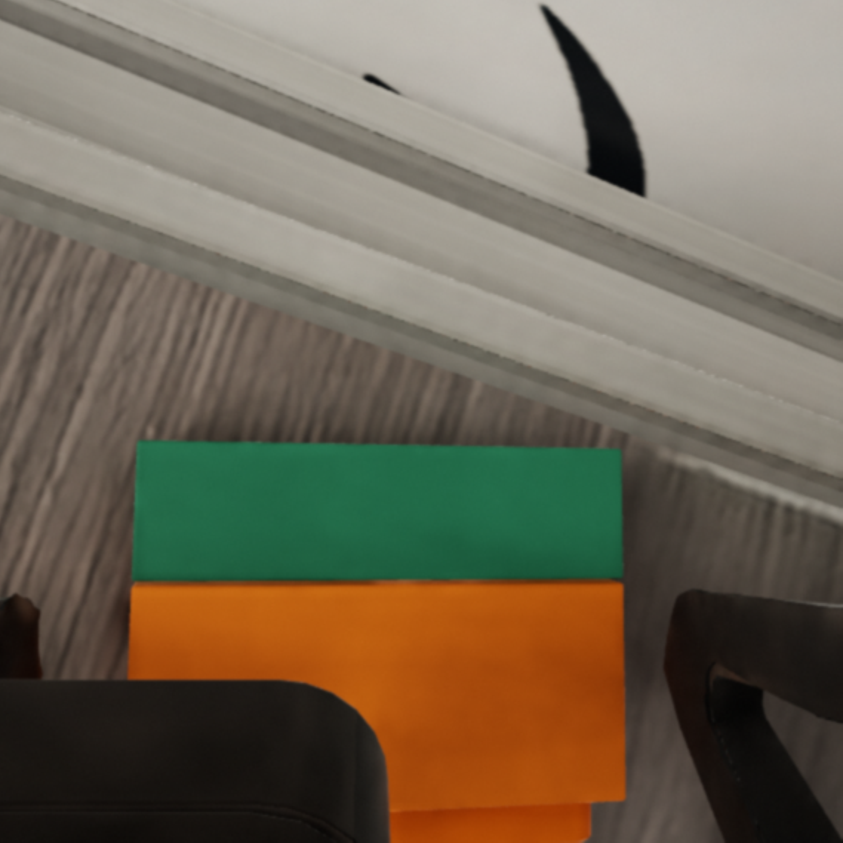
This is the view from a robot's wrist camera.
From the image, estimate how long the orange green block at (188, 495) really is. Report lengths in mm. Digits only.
64

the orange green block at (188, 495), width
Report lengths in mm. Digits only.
17

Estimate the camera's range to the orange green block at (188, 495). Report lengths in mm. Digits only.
114

